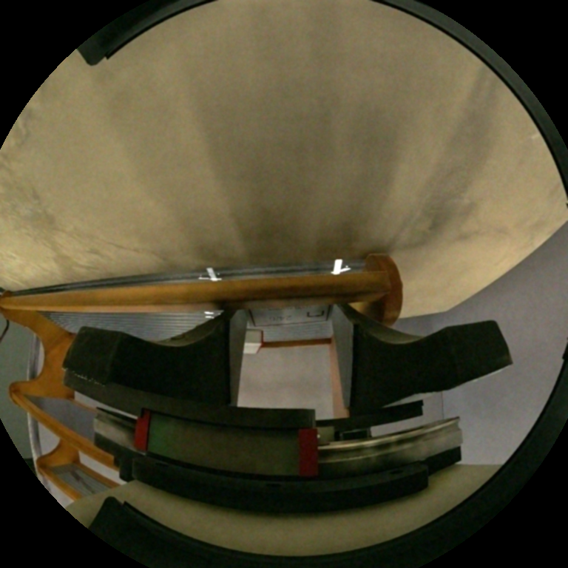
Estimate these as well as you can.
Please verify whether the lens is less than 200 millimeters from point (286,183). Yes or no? yes
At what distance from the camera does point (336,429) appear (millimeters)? ~64 millimeters
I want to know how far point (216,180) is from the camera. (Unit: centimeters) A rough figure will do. ~7 centimeters
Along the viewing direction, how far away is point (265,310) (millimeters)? ~134 millimeters
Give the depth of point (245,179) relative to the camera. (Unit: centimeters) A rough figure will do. ~7 centimeters
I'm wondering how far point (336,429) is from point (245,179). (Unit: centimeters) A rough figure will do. ~10 centimeters
